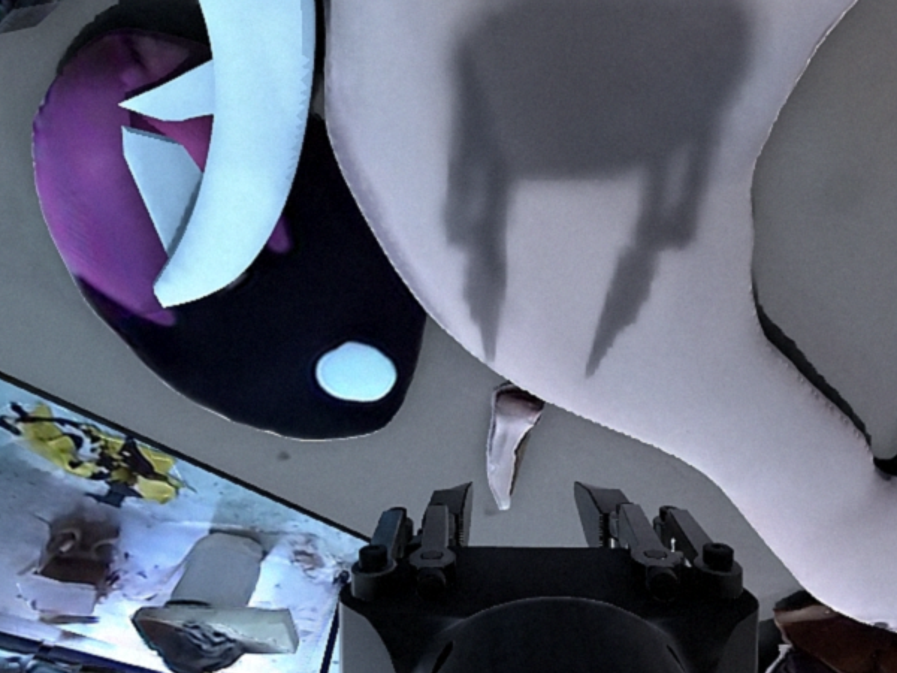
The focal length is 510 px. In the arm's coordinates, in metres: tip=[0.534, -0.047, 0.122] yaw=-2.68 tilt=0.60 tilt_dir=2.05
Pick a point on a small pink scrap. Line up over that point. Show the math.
Small pink scrap: pixel (513, 441)
Going straight down, the gripper lands at: (517, 390)
Error right in the image ≈ -0.002 m
Error up in the image ≈ -0.033 m
Image right, in the arm's axes = (cos(yaw), sin(yaw)) = (cos(-2.68), sin(-2.68)) = (-0.895, -0.445)
Image up, in the arm's axes = (-sin(yaw), cos(yaw)) = (0.445, -0.895)
Move = error right · image right + error up · image up = -0.002 · (-0.895, -0.445) + (-0.033) · (0.445, -0.895) = (-0.013, 0.030) m
New position = tip + move = (0.534, -0.047) + (-0.013, 0.030) = (0.521, -0.017) m
Length of the move = √((-0.013)² + 0.030²) = 0.033 m
Lined up before the move (within 0.02 m)? 0.033 ≥ 0.02, so no
